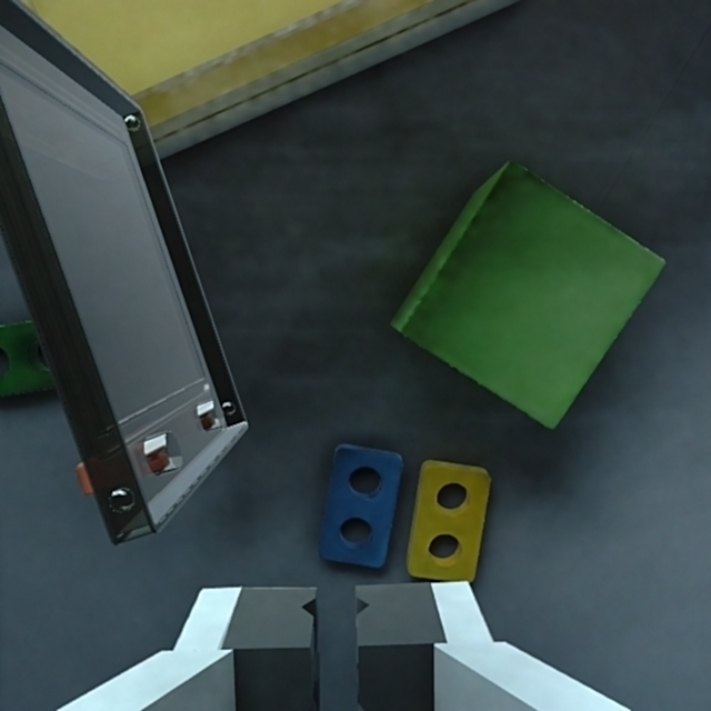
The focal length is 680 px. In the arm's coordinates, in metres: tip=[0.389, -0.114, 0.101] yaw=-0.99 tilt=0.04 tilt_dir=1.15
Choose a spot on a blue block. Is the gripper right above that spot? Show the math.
Blue block: pixel (379, 513)
Going straight down, the gripper lands at: (351, 413)
Error right in the picture ≈ 0.010 m
Error up in the picture ≈ -0.038 m
Picture right, in the arm's axes = (cos(yaw), sin(yaw)) = (cos(-0.99), sin(-0.99)) = (0.549, -0.836)
Picture up, in the arm's axes = (-sin(yaw), cos(yaw)) = (0.836, 0.549)
Move = error right × picture right + error up × picture up = 0.010 × (0.549, -0.836) + (-0.038) × (0.836, 0.549) = (-0.026, -0.029) m
New position = tip + move = (0.389, -0.114) + (-0.026, -0.029) = (0.363, -0.143) m
Distance to move = √((-0.026)² + (-0.029)²) = 0.039 m
Lined up (within 0.02 m)? 0.039 ≥ 0.02, so no
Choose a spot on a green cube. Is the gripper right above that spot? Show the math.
Green cube: pixel (511, 296)
Going straight down, the gripper lands at: (351, 413)
Error right in the picture ≈ 0.048 m
Error up in the picture ≈ 0.044 m
Picture right, in the arm's axes = (cos(yaw), sin(yaw)) = (cos(-0.99), sin(-0.99)) = (0.549, -0.836)
Picture up, in the arm's axes = (-sin(yaw), cos(yaw)) = (0.836, 0.549)
Move = error right × picture right + error up × picture up = 0.048 × (0.549, -0.836) + 0.044 × (0.836, 0.549) = (0.063, -0.016) m
New position = tip + move = (0.389, -0.114) + (0.063, -0.016) = (0.452, -0.130) m
Distance to move = √(0.063² + (-0.016)²) = 0.065 m
Lined up (within 0.02 m)? 0.065 ≥ 0.02, so no
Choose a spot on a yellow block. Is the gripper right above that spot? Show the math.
Yellow block: pixel (417, 562)
Going straight down, the gripper lands at: (351, 413)
Error right in the picture ≈ 0.024 m
Error up in the picture ≈ -0.056 m
Picture right, in the arm's axes = (cos(yaw), sin(yaw)) = (cos(-0.99), sin(-0.99)) = (0.549, -0.836)
Picture up, in the arm's axes = (-sin(yaw), cos(yaw)) = (0.836, 0.549)
Move = error right × picture right + error up × picture up = 0.024 × (0.549, -0.836) + (-0.056) × (0.836, 0.549) = (-0.034, -0.051) m
New position = tip + move = (0.389, -0.114) + (-0.034, -0.051) = (0.355, -0.165) m
Distance to move = √((-0.034)² + (-0.051)²) = 0.061 m
Lined up (within 0.02 m)? 0.061 ≥ 0.02, so no
